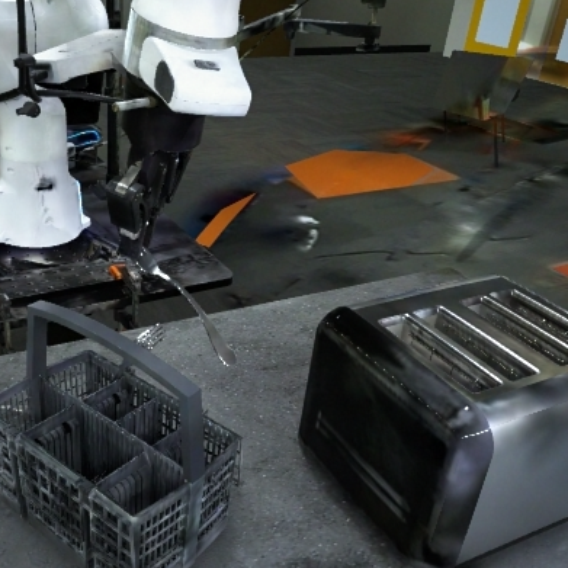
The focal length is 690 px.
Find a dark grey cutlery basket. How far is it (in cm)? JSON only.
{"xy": [150, 480], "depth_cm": 65.6}
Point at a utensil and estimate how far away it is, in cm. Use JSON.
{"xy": [224, 349], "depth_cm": 71.3}
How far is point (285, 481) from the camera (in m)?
0.779
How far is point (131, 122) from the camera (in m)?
0.590
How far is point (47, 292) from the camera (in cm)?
109.7
